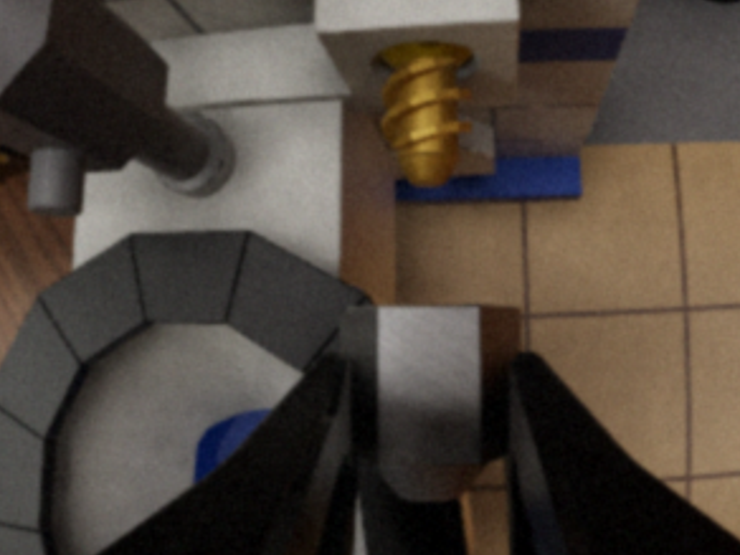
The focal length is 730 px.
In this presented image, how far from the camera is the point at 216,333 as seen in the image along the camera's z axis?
13.5cm

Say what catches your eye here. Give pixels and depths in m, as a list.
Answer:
- nut (452,378): 0.088 m

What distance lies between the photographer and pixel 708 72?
0.214m

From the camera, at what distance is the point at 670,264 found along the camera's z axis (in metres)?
0.211

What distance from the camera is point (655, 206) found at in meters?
0.214

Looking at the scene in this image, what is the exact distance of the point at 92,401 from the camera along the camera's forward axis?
0.135 metres

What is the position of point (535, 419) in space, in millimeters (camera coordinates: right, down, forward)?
(18, 15, 76)

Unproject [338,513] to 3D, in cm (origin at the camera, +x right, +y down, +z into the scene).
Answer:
(-0.4, 3.0, 9.0)

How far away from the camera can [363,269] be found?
0.140 m

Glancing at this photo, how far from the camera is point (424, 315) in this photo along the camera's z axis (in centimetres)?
8.9

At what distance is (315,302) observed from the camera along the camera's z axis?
0.116m

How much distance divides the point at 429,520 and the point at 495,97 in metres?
0.071

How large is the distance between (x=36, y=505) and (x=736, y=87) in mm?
229

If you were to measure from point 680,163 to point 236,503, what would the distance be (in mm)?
195
